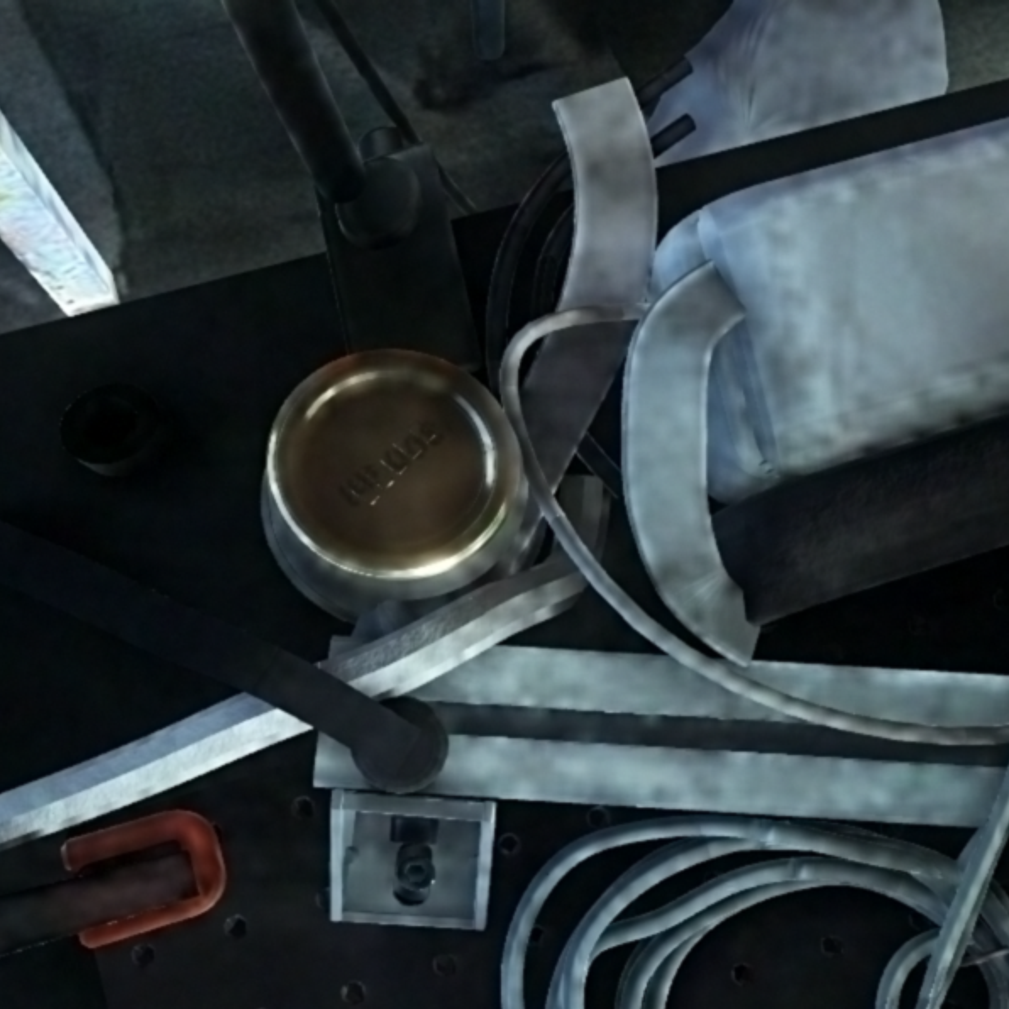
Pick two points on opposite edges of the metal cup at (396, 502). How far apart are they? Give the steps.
Actual size ≈ 6.2 cm
Edges: (347, 356), (428, 597)
Size in pixels = sqrt((428 - 347)^2 + (597 - 356)^2) = 254 px
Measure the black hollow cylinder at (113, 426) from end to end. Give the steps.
Actual size ≈ 2.9 cm
Edges: (74, 400), (160, 458)
Size in pixels = sqrt((160 - 74)^2 + (458 - 400)^2) = 104 px
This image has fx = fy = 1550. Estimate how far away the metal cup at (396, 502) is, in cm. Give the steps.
Distance = focal length * actual size / size in pixels = 1550 * 6.2 / 254 = 37.8 cm
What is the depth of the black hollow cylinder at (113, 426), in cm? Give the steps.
Distance = focal length * actual size / size in pixels = 1550 * 2.9 / 104 = 43.2 cm
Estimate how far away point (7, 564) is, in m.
0.415
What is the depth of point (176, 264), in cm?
129.3
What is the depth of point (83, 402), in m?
0.429
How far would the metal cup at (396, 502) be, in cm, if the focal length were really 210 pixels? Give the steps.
Distance = focal length * actual size / size in pixels = 210 * 6.2 / 254 = 5.1 cm
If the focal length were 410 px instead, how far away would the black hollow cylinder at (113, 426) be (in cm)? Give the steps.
Distance = focal length * actual size / size in pixels = 410 * 2.9 / 104 = 11.4 cm
